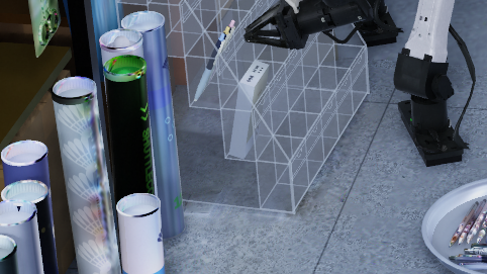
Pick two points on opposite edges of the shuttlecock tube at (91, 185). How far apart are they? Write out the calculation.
True size ≈ 6.7 cm
Opposite edges: (65, 190), (108, 183)
Size in the image = √((108 - 65)² + (190 - 183)²) = 44 px
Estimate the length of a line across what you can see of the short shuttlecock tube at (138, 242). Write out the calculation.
True size ≈ 6.5 cm
Opposite edges: (120, 244), (162, 240)
Size in the image = √((162 - 120)² + (244 - 240)²) = 42 px
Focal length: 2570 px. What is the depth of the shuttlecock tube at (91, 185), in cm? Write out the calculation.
Distance from the camera = focal length · true size / size in the image = 2570 · 6.7 / 44 = 391.3 cm
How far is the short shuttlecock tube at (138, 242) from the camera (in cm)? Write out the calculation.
Distance from the camera = focal length · true size / size in the image = 2570 · 6.5 / 42 = 397.7 cm
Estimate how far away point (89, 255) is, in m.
4.020
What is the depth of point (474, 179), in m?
4.373
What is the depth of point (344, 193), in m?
4.359
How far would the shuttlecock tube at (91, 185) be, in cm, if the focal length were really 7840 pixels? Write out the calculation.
Distance from the camera = focal length · true size / size in the image = 7840 · 6.7 / 44 = 1193.8 cm
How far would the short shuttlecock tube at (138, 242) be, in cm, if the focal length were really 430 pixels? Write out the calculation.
Distance from the camera = focal length · true size / size in the image = 430 · 6.5 / 42 = 66.5 cm
